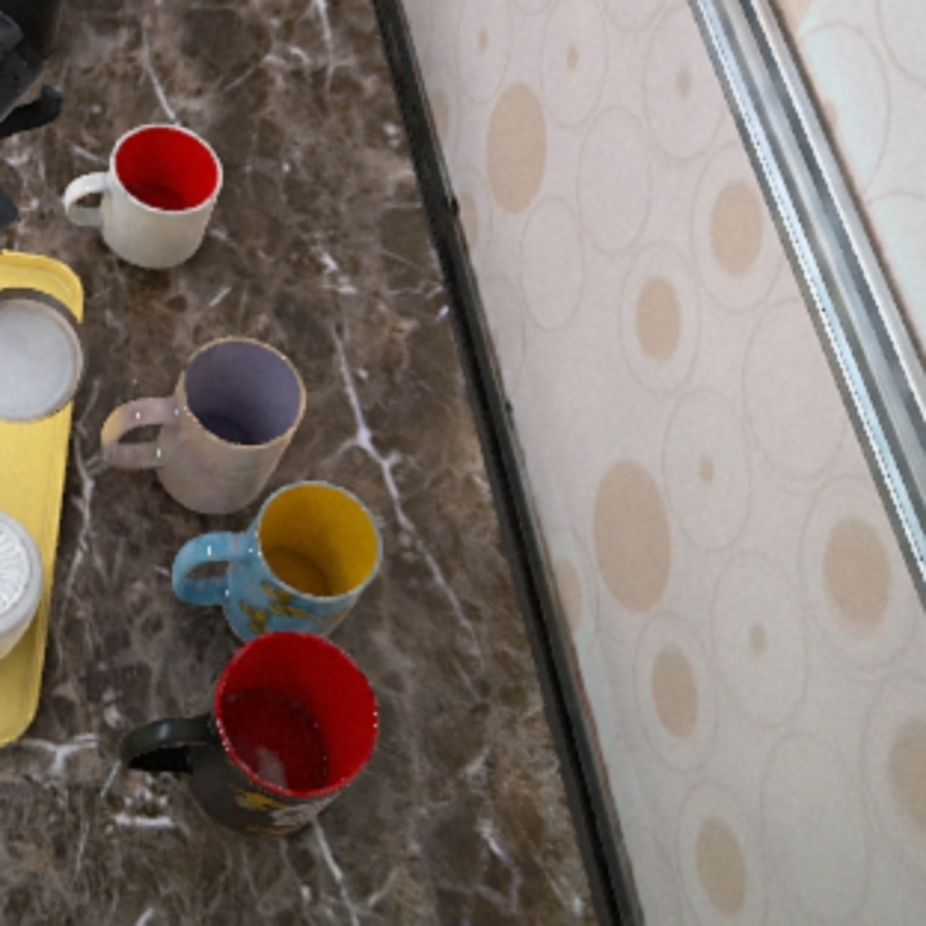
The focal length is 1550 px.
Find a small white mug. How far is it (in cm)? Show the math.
Pixel: (155, 194)
Edges: (110, 248), (194, 133)
Apparent size = √((194 − 110)² + (248 − 133)²) = 142 px
True size ≈ 11.1 cm
Distance = focal length × true size / apparent size = 1550 × 11.1 / 142 = 121.2 cm
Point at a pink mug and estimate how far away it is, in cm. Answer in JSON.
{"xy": [230, 396], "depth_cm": 113.4}
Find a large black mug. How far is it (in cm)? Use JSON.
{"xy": [259, 710], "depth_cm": 105.3}
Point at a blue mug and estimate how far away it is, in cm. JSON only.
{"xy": [310, 565], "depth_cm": 111.4}
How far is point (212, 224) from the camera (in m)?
1.257
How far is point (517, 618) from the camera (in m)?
1.140
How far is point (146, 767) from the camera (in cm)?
98.2
